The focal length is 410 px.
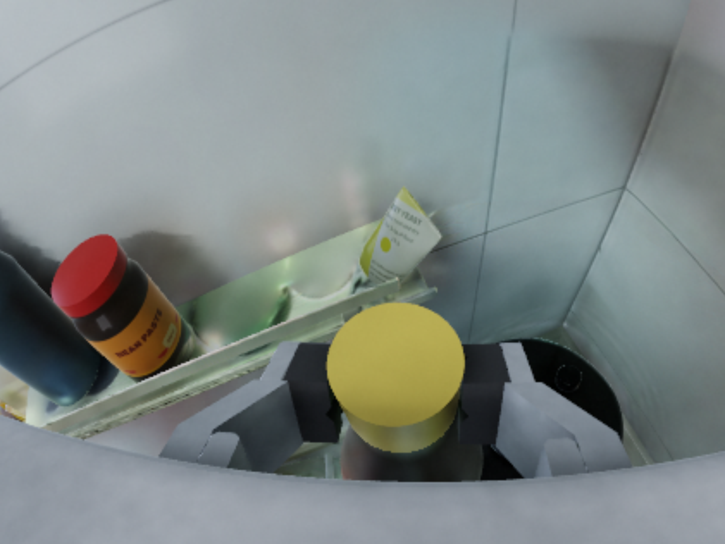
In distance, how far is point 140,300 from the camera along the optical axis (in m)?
0.244

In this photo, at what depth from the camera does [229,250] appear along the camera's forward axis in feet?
1.113

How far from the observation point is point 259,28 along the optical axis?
21.9 cm

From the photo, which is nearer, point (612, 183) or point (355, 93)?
point (355, 93)

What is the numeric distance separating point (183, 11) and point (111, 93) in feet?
0.217

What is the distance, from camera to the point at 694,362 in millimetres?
416

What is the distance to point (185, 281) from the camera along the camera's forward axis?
344 millimetres

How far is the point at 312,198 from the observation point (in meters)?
0.332

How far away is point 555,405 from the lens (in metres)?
0.065

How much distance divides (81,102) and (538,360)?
0.555 meters

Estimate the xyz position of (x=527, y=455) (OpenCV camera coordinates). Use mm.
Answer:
(31, 36, 70)

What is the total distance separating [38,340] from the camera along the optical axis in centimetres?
24.2

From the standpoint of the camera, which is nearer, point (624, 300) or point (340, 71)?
point (340, 71)

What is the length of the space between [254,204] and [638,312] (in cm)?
54.2

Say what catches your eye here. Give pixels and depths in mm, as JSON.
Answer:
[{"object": "dark bottle", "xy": [7, 327], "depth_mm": 216}, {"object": "red-lidded jar", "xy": [112, 288], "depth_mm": 222}]

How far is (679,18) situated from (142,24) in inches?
18.31

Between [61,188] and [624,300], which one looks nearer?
[61,188]

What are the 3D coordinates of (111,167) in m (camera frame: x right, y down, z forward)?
(-0.174, -0.073, 0.245)
